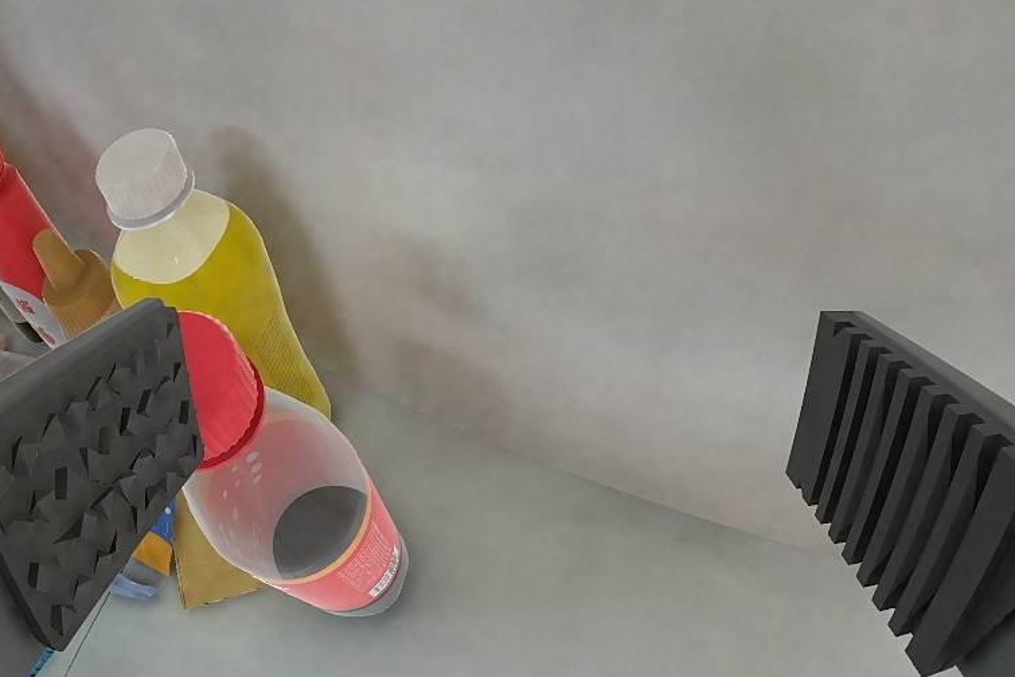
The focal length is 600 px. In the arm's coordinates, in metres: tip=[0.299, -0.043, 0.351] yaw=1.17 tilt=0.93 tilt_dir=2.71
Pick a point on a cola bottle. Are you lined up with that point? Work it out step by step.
Cola bottle: pixel (336, 532)
Spot straight below the gripper: (481, 610)
Gap right in the image: about -0.044 m
Gap up in the image: about 0.005 m
Image right, in the arm's axes = (cos(yaw), sin(yaw)) = (cos(1.17), sin(1.17)) = (0.390, 0.921)
Image up, in the arm's axes = (-sin(yaw), cos(yaw)) = (-0.921, 0.390)
Move = gap right * image right + gap up * image up = -0.044 * (0.390, 0.921) + 0.005 * (-0.921, 0.390) = (-0.022, -0.039) m
Goal = tip + move = (0.299, -0.043) + (-0.022, -0.039) = (0.277, -0.082) m
Distance to move = sqrt((-0.022)^2 + (-0.039)^2) = 0.045 m
Lined up (within 0.02 m)? 0.045 >= 0.02, so no
